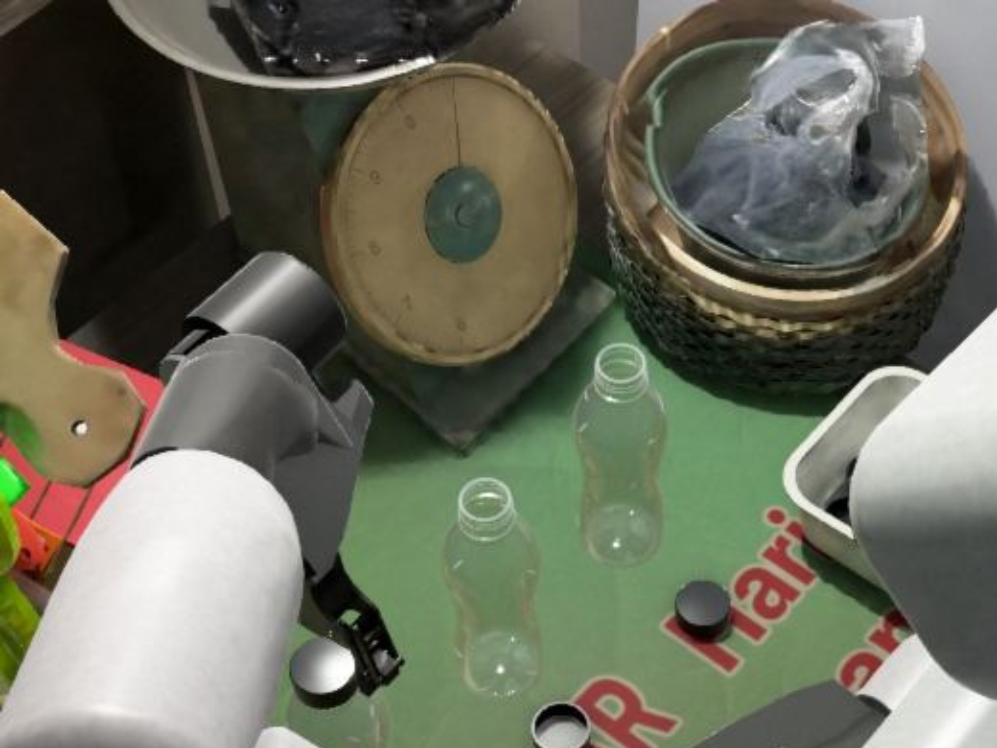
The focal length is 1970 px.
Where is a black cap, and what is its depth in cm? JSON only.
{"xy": [710, 599], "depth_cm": 141.0}
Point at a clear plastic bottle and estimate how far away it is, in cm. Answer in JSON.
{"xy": [620, 436], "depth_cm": 131.9}
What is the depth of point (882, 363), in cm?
153.3
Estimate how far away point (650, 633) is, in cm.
141.3
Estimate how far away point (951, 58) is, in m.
1.555
